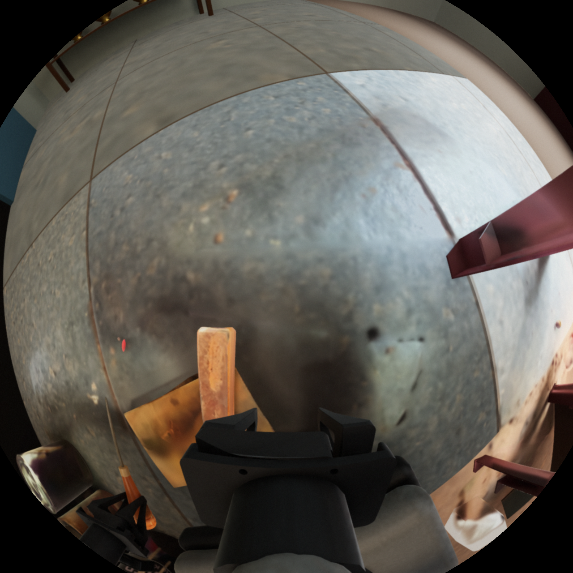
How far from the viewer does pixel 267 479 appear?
0.072m

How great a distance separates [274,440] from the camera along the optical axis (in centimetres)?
9.6

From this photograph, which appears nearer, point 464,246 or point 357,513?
point 357,513

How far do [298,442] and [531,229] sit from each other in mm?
456

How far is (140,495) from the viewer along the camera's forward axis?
0.188 m

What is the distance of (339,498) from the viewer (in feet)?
0.215

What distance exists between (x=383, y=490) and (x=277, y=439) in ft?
0.213

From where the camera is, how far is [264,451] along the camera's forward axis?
8.9 centimetres

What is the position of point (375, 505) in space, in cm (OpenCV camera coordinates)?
(4.8, 11.9, 7.4)

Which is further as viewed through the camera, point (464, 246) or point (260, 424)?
point (464, 246)

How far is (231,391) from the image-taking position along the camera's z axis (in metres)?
0.259

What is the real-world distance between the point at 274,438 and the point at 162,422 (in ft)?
0.916

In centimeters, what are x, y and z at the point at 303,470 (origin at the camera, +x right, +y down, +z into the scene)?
(0.7, 7.9, 7.5)

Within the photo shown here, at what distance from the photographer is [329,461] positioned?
7.8cm

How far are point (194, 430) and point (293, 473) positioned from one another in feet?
0.878

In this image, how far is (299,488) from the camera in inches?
2.58

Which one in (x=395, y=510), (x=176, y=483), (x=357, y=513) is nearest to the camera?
(x=357, y=513)
